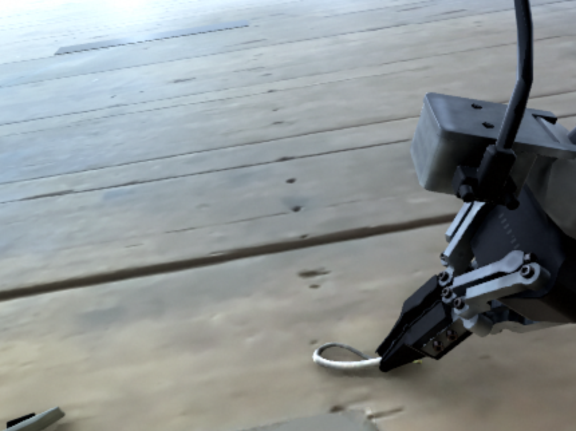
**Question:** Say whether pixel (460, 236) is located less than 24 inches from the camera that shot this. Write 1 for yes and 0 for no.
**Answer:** 1

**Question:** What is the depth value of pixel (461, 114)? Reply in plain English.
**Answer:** In camera coordinates, pixel (461, 114) has a depth of 8.4 inches.

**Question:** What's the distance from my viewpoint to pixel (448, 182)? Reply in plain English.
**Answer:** Seen from the camera, pixel (448, 182) lies at a depth of 8.3 inches.

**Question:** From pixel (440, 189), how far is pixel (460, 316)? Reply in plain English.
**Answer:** The 3D distance between pixel (440, 189) and pixel (460, 316) comes to 3.1 inches.

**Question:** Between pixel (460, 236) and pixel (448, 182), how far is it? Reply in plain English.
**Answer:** Measured in 3D, the distance from pixel (448, 182) to pixel (460, 236) is 2.6 inches.

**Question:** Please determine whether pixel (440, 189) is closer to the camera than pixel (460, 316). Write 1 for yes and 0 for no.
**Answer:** 1

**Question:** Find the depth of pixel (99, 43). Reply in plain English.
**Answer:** From the look of it, pixel (99, 43) is 43.4 inches from the camera.

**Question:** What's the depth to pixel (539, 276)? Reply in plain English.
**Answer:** The distance between the camera and pixel (539, 276) comes out to 8.1 inches.

